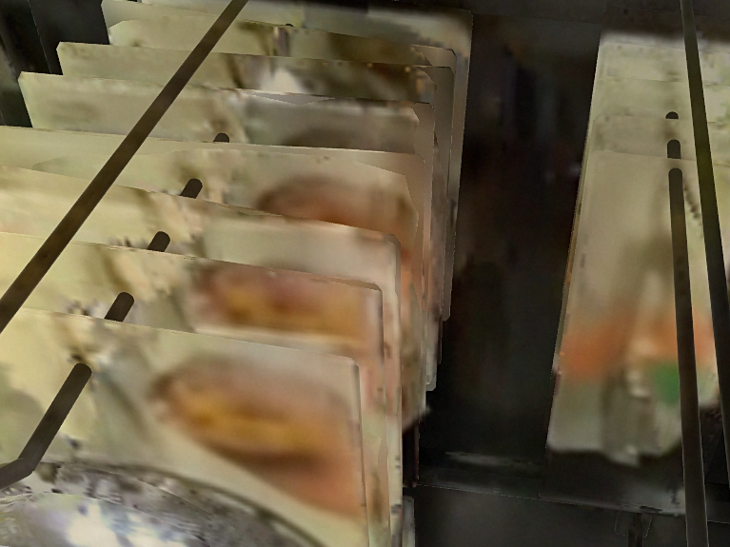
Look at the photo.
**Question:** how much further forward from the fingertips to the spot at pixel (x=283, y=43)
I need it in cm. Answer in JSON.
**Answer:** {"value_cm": 34.2}

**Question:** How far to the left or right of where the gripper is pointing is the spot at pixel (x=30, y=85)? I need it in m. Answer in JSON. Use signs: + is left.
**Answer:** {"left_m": 0.165}

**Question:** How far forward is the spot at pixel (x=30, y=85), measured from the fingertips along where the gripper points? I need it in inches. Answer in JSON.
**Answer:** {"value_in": 11.3}

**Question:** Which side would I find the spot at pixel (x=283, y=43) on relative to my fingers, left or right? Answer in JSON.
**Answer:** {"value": "left"}

